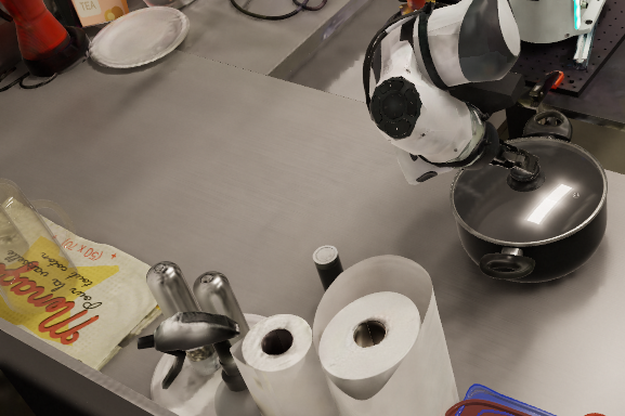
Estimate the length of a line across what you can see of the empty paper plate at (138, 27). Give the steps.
Physical size ≈ 23.8 cm
Edges: (89, 54), (189, 21)
Size in pixels = sqrt((189 - 89)^2 + (54 - 21)^2) = 105 px
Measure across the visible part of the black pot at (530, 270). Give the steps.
Physical size ≈ 21.2 cm
Edges: (469, 255), (604, 235)
Size in pixels = sqrt((604 - 469)^2 + (255 - 235)^2) = 136 px
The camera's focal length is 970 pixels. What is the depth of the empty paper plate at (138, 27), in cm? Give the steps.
Depth = focal length * physical size / size in pixels = 970 * 23.8 / 105 = 219.9 cm
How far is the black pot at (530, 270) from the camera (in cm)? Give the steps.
Depth = focal length * physical size / size in pixels = 970 * 21.2 / 136 = 151.2 cm
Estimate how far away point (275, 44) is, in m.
2.151
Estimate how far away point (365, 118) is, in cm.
190.5
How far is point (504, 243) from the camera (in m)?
1.445
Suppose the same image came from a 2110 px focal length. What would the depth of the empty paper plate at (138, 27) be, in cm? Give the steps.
Depth = focal length * physical size / size in pixels = 2110 * 23.8 / 105 = 478.3 cm
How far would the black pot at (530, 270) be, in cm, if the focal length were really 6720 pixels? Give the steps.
Depth = focal length * physical size / size in pixels = 6720 * 21.2 / 136 = 1047.5 cm
